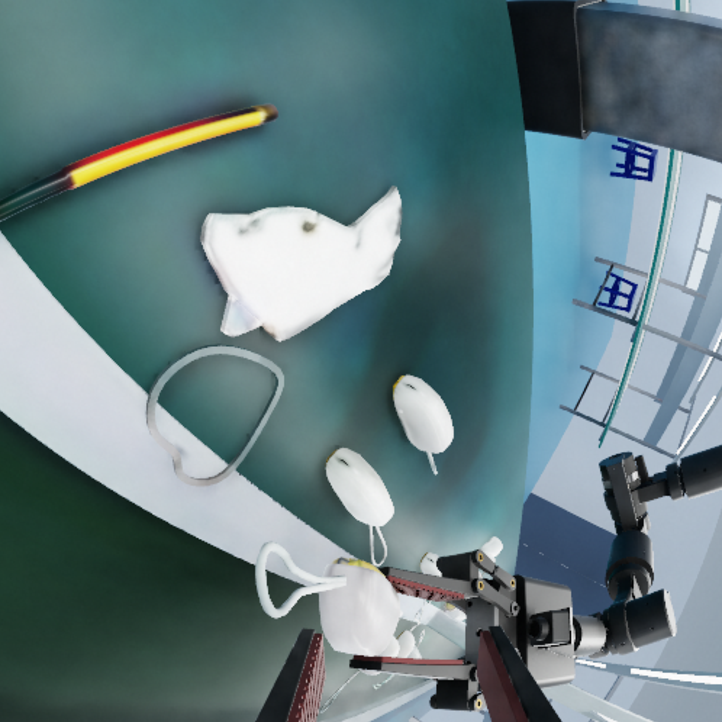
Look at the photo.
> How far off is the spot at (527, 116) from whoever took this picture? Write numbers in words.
thirty-eight centimetres
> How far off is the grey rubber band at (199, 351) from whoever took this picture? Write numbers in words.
nineteen centimetres
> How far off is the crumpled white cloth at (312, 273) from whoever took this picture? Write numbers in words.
twenty-two centimetres
